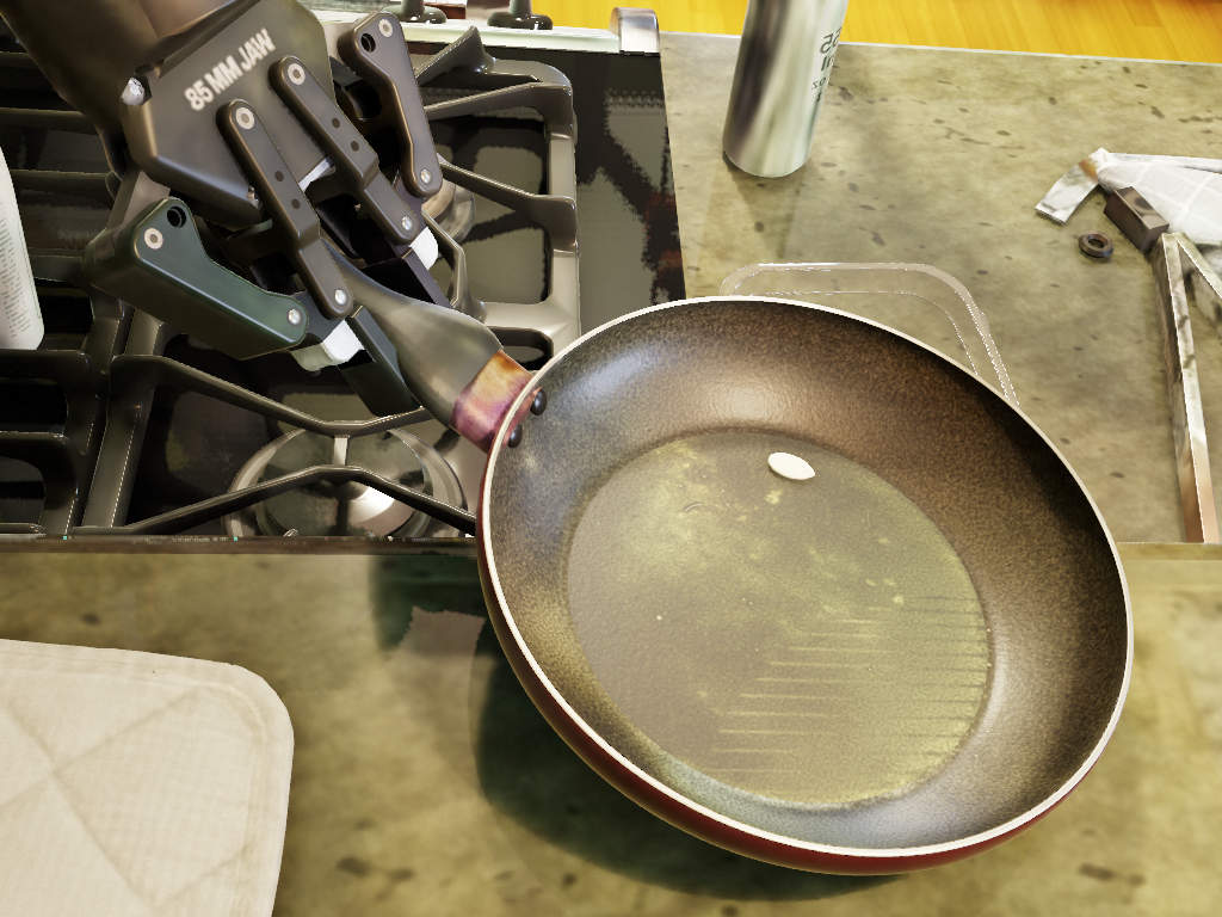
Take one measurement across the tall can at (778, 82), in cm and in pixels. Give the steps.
Physical span ≈ 5.5 cm
Edge pixels: (734, 74), (825, 92)
Span in pixels = sqrt((825 - 734)^2 + (92 - 74)^2) = 93 px
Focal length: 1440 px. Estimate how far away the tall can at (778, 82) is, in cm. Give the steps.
Depth = focal length * physical span / span in pixels = 1440 * 5.5 / 93 = 85.2 cm
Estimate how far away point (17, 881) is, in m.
0.386
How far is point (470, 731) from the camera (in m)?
0.437
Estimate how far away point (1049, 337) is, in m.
0.827
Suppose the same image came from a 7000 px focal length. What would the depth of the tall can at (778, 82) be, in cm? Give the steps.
Depth = focal length * physical span / span in pixels = 7000 * 5.5 / 93 = 414.0 cm
